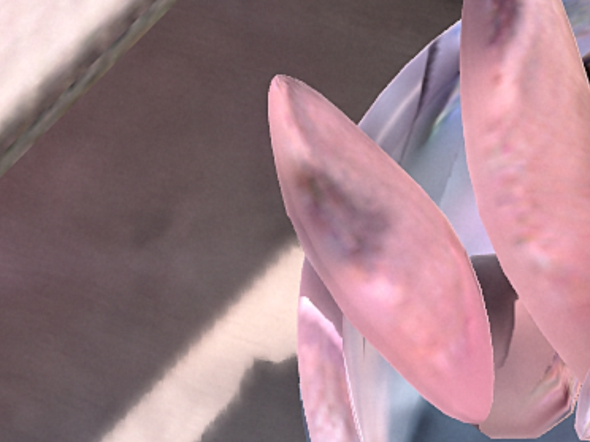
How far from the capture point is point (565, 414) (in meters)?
0.469

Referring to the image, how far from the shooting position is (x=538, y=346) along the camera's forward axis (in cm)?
40.6

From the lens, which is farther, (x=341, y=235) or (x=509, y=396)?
(x=509, y=396)

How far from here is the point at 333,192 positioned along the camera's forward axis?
33.9cm

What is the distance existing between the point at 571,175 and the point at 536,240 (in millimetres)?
16

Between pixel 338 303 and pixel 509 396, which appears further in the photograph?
pixel 509 396

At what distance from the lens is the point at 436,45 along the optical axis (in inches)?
15.10

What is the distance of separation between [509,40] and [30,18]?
11.1 cm

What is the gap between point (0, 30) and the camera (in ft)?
0.939

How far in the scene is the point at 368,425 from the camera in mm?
409

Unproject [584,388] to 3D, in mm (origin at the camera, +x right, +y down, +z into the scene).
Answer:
(58, 34, 305)

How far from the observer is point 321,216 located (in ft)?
1.115

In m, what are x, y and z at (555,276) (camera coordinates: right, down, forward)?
(0.055, 0.012, 0.321)

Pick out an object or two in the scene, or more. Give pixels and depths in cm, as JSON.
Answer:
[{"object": "sweet potato", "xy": [367, 251], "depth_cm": 33.6}]

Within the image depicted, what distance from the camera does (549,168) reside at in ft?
1.068

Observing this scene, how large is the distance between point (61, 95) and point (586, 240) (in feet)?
0.379
